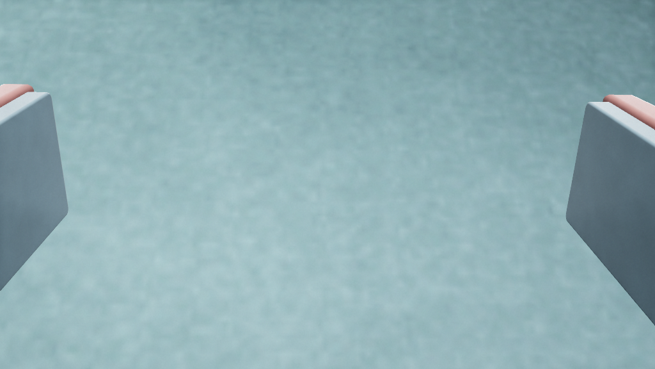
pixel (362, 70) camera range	51cm
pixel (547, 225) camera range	46cm
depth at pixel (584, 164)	9cm
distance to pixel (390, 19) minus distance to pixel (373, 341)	12cm
